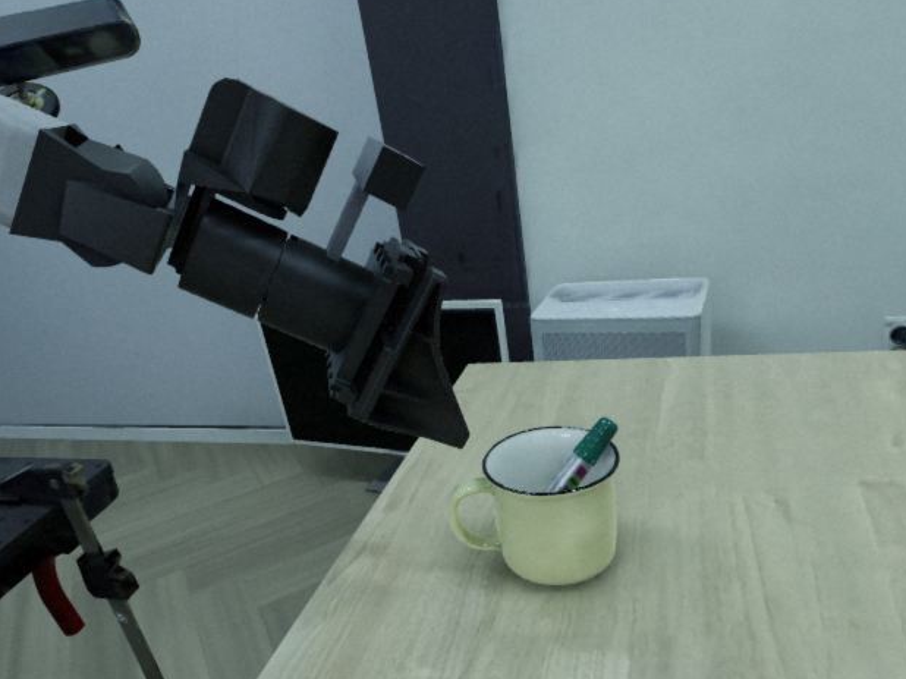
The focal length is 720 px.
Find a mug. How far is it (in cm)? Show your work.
Position in the image: (524, 467)
Opposite edges: (447, 501), (615, 508)
Size in pixels = √((615 - 447)² + (508 - 501)²) = 168 px
Actual size ≈ 11.8 cm
Depth = focal length × actual size / size in pixels = 720 × 11.8 / 168 = 50.6 cm
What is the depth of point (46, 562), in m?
0.66
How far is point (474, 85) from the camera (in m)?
1.67
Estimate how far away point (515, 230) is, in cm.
179.8
